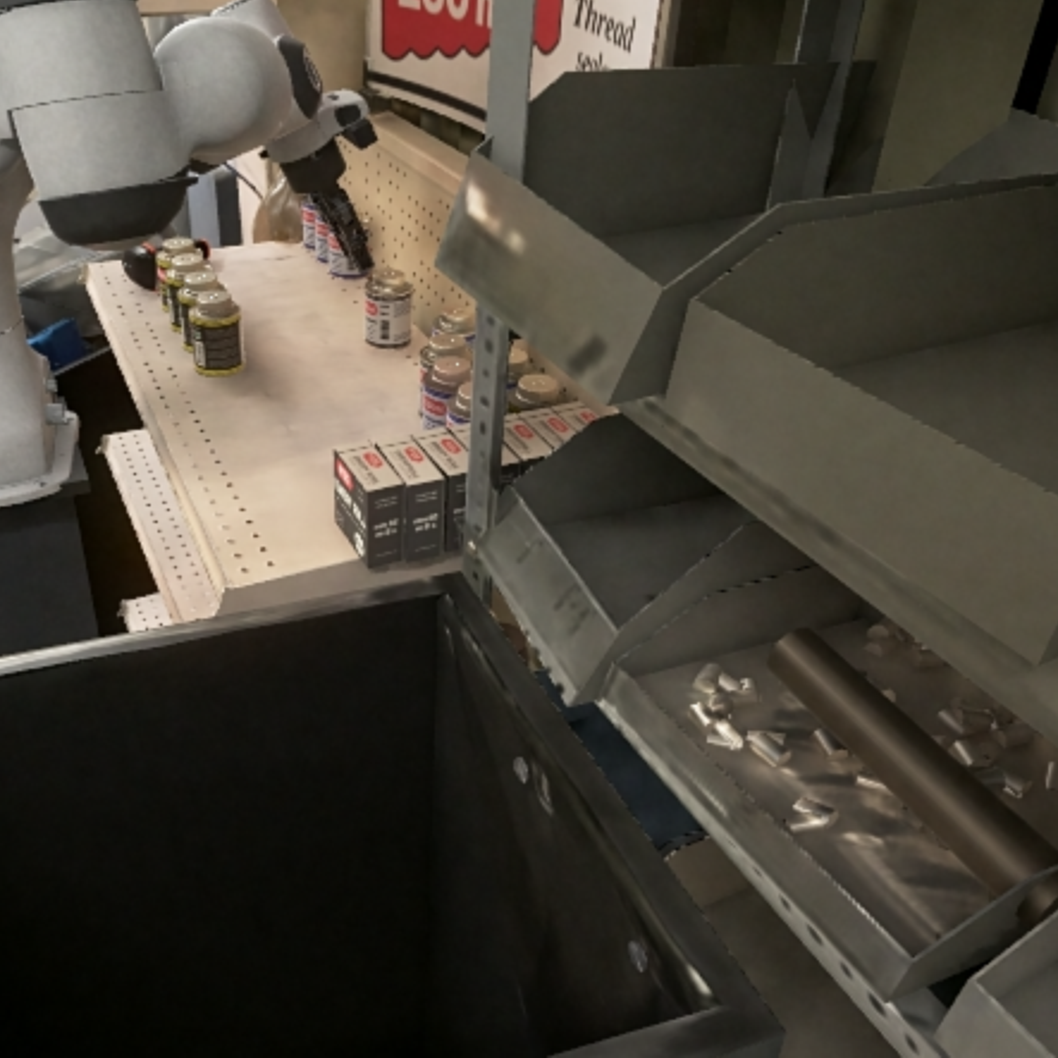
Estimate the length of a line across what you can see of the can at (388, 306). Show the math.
Actual size ≈ 10.9 cm
Opposite edges: (388, 268), (388, 350)
Size in pixels = 350 − 268 = 82 px
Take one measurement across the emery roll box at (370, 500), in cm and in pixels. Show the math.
Actual size ≈ 12.4 cm
Opposite edges: (370, 441), (370, 568)
Size in pixels = 568 − 441 = 127 px
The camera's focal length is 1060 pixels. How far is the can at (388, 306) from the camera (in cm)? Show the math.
Depth = focal length × actual size ÷ size in pixels = 1060 × 10.9 ÷ 82 = 140.9 cm
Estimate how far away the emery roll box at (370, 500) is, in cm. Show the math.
Depth = focal length × actual size ÷ size in pixels = 1060 × 12.4 ÷ 127 = 103.5 cm
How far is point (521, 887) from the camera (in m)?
0.866
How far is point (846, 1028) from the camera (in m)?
0.876
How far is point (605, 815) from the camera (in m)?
0.710
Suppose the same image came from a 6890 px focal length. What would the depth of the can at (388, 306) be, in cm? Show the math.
Depth = focal length × actual size ÷ size in pixels = 6890 × 10.9 ÷ 82 = 915.9 cm
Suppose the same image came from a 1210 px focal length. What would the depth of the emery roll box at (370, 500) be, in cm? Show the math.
Depth = focal length × actual size ÷ size in pixels = 1210 × 12.4 ÷ 127 = 118.1 cm
